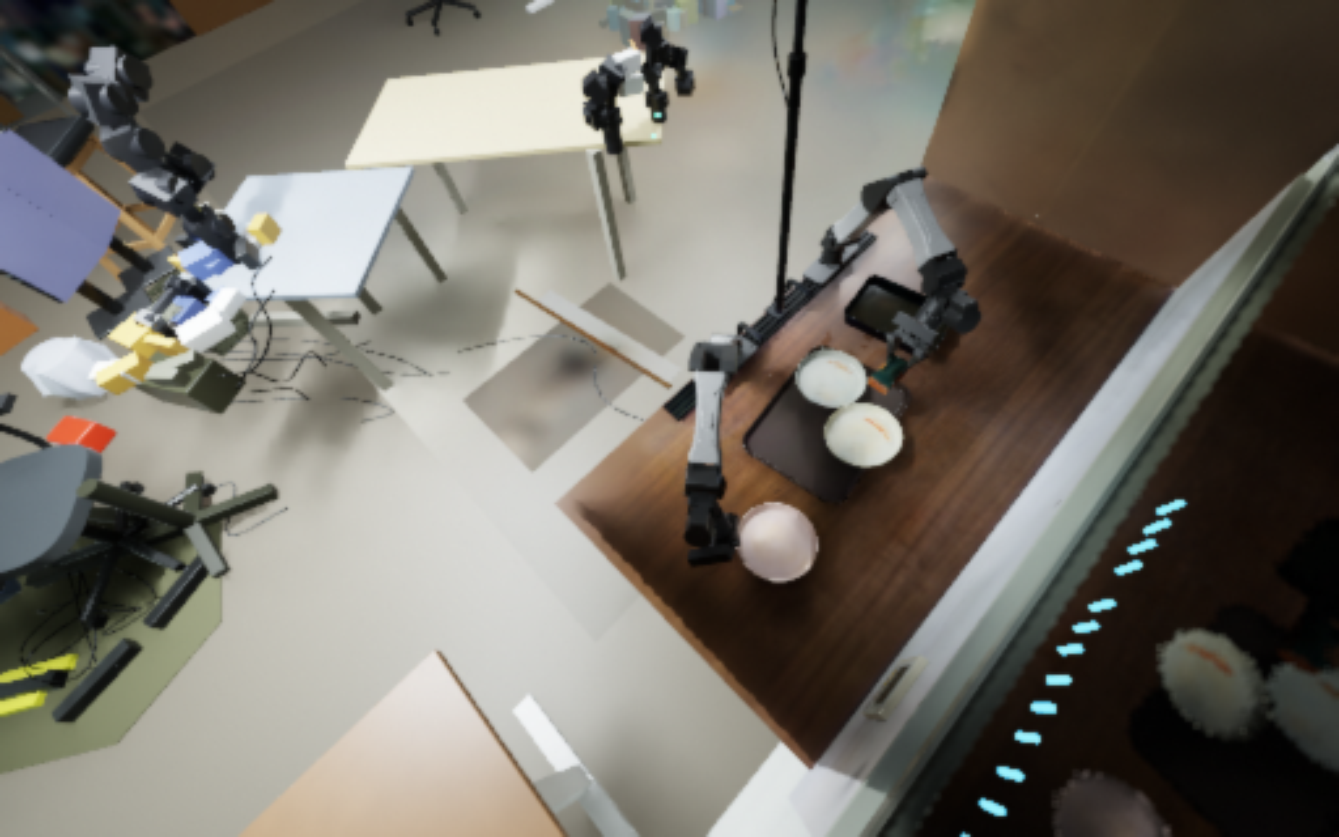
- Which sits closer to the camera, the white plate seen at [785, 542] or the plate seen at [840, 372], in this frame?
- The white plate
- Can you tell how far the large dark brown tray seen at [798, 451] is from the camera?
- 1.3m
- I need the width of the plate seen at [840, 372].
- 0.2m
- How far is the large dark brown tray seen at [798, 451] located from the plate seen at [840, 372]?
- 0.3m
